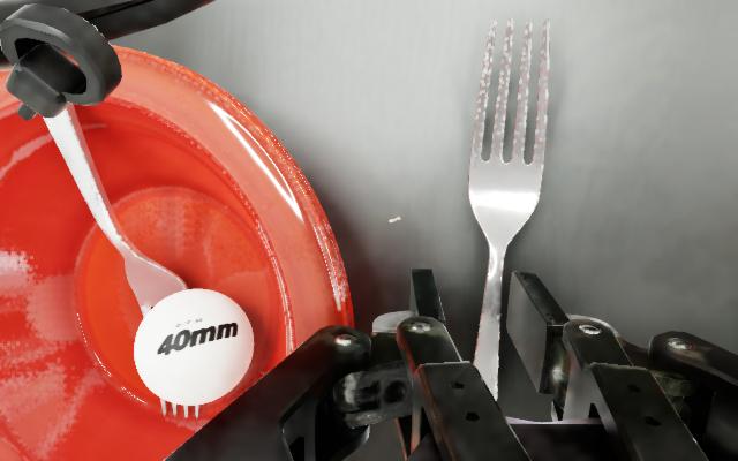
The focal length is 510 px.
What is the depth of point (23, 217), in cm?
19.6
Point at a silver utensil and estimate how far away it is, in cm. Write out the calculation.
Location: (495, 193)
Endpoints: (470, 204), (533, 210)
Span in the image = sqrt((533 - 470)^2 + (210 - 204)^2) = 63 px
Physical span: about 2.1 cm
Depth = focal length * physical span / span in the image = 510 * 2.1 / 63 = 17.0 cm
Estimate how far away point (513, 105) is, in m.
0.176
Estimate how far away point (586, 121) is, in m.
0.171
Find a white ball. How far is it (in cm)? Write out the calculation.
Location: (206, 333)
Endpoints: (153, 306), (234, 387)
Span in the image = sqrt((234 - 153)^2 + (387 - 306)^2) = 115 px
Physical span: about 3.8 cm
Depth = focal length * physical span / span in the image = 510 * 3.8 / 115 = 16.9 cm
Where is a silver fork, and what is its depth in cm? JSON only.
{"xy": [138, 266], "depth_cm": 18.8}
